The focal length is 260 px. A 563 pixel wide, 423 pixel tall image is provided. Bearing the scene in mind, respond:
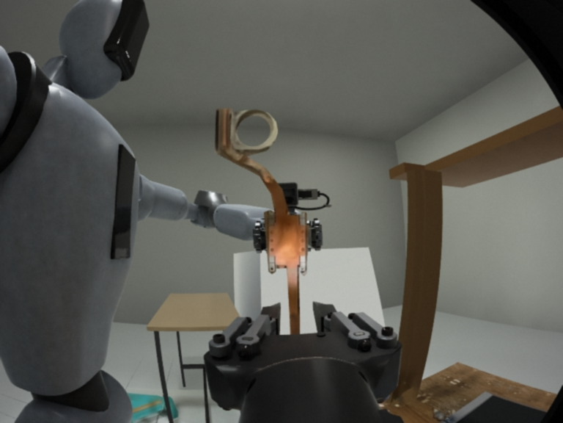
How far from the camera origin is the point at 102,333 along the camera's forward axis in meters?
0.268

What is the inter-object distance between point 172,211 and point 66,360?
0.457m

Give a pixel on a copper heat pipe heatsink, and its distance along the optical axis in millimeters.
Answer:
[286,251], 236 millimeters

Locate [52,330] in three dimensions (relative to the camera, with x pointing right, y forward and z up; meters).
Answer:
(-0.230, 0.175, -0.119)

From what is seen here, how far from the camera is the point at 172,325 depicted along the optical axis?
0.969 meters

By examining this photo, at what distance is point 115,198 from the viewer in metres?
0.267

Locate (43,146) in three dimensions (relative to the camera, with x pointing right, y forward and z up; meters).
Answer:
(-0.208, 0.160, 0.057)

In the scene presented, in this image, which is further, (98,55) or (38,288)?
(98,55)

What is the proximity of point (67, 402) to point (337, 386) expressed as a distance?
363 mm

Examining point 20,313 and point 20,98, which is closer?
point 20,98

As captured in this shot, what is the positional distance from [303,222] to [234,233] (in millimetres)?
383

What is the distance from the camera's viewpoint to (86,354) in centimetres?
22.5

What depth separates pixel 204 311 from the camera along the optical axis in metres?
1.267

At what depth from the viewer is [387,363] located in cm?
9.3

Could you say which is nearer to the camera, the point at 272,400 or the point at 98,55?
the point at 272,400

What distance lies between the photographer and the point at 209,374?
101mm

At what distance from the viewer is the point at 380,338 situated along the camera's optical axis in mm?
104

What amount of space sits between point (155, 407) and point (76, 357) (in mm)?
1335
